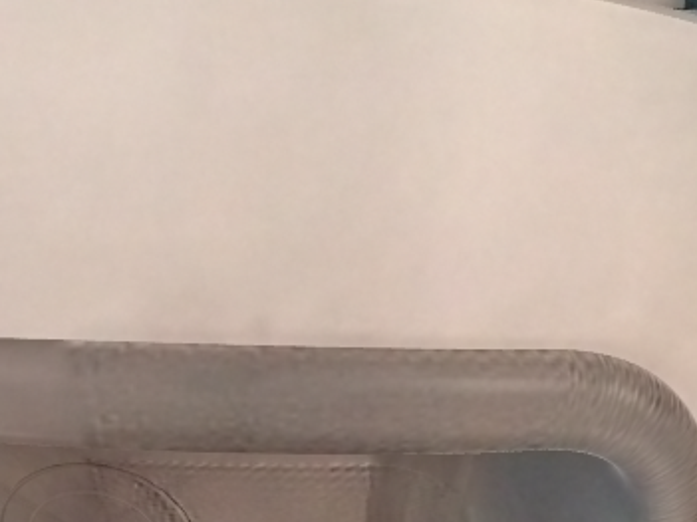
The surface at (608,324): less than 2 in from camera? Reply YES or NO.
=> NO
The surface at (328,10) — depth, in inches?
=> 2.8
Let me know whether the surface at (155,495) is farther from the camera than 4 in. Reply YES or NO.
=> YES
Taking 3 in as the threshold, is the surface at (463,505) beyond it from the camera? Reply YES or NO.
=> YES
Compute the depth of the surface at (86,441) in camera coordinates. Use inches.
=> 3.0
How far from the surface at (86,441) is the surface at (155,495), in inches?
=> 3.8
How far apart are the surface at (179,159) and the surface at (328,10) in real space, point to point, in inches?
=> 0.9
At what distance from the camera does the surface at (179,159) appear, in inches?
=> 2.9
